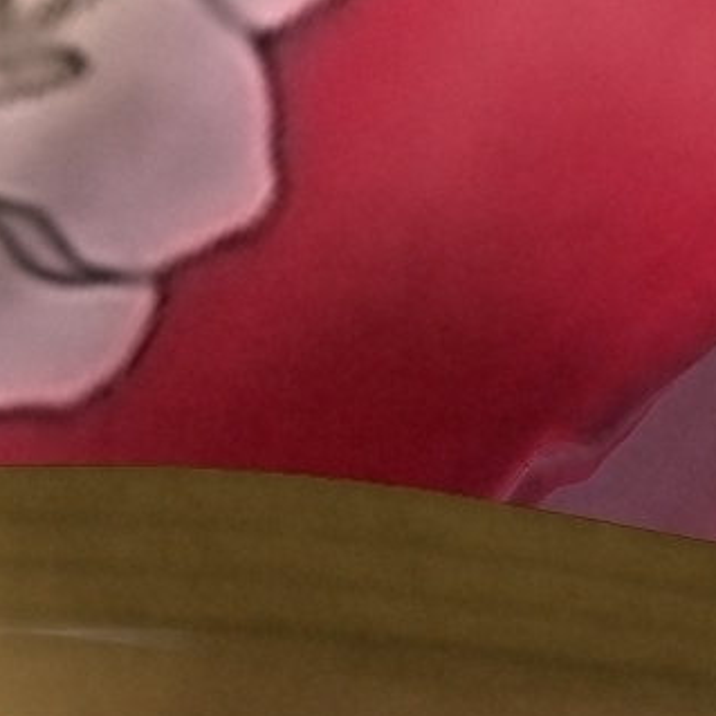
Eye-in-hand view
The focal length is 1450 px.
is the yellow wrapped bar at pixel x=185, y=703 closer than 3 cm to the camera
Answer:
nope
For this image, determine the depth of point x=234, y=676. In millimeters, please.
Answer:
70 mm
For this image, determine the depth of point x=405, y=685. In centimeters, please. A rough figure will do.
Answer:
7 cm
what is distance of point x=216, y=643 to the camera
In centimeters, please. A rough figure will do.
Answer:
7 cm
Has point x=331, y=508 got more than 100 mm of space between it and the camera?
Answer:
nope
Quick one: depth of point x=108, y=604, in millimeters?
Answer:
70 mm
